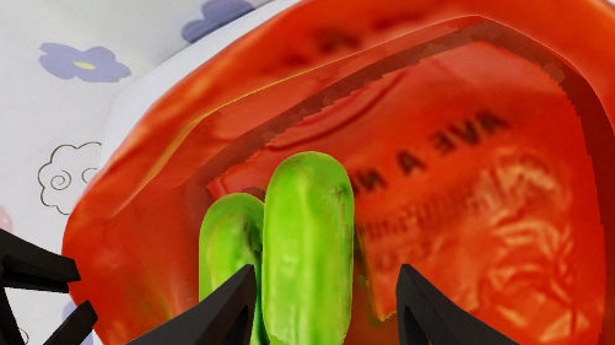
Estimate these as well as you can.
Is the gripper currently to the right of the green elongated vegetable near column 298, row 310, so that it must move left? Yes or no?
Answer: yes
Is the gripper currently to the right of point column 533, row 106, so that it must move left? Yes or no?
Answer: no
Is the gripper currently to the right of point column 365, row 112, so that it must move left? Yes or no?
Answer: no
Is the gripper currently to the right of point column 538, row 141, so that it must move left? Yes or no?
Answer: no
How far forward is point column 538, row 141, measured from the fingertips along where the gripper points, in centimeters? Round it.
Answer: 4 cm more.
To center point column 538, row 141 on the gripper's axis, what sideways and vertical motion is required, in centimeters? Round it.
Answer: Shift 10 cm right and 4 cm up.
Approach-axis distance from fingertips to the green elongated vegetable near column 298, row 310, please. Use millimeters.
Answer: Approximately 8 mm.
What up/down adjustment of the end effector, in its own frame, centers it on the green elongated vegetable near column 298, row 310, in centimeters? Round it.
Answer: You'd move 3 cm down.
